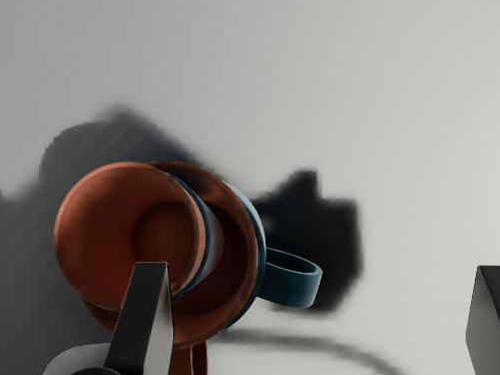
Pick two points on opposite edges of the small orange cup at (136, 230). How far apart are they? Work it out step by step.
Physical size ≈ 4.2 cm
Edge pixels: (55, 255), (200, 212)
Size in the image = √((200 − 55)² + (255 − 212)²) = 151 px
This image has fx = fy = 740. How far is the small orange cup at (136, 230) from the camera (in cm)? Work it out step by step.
Depth = focal length × physical size ÷ size in the image = 740 × 4.2 ÷ 151 = 20.6 cm
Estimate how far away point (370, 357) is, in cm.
29.4
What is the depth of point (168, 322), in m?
0.17
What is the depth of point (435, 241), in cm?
28.2
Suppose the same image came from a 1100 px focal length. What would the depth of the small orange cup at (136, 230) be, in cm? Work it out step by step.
Depth = focal length × physical size ÷ size in the image = 1100 × 4.2 ÷ 151 = 30.6 cm
